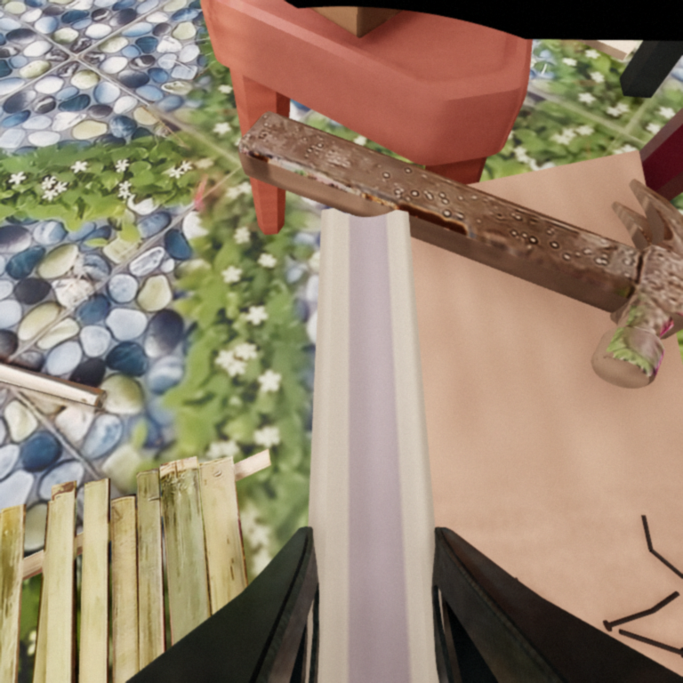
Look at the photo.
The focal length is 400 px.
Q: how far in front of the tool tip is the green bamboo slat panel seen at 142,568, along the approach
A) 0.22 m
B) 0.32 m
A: A
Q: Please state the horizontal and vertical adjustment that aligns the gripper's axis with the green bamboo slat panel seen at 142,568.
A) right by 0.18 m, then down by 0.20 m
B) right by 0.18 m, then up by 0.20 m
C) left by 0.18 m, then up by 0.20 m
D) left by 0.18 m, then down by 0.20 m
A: D
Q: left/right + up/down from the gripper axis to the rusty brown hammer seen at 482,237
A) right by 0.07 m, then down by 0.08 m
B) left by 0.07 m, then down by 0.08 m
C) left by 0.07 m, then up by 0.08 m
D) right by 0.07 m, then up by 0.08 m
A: D
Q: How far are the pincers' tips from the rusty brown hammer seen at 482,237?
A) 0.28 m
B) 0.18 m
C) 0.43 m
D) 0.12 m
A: B
